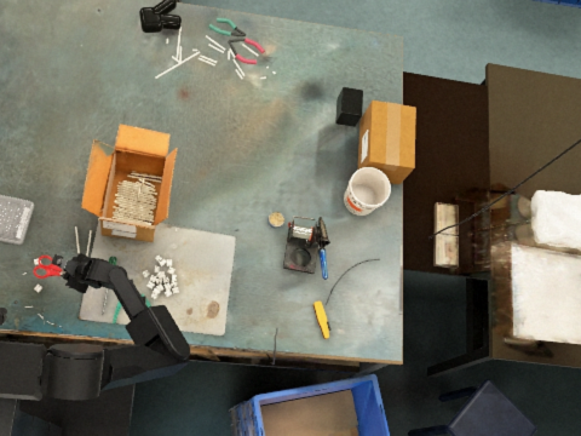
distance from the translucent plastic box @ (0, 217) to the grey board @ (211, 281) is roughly 0.7 meters
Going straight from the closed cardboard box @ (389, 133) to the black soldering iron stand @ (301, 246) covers 0.5 meters.
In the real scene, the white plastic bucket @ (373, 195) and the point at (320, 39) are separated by 0.6 meters, point to point.
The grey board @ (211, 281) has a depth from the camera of 2.4 meters.
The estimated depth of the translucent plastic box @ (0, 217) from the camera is 2.3 meters.
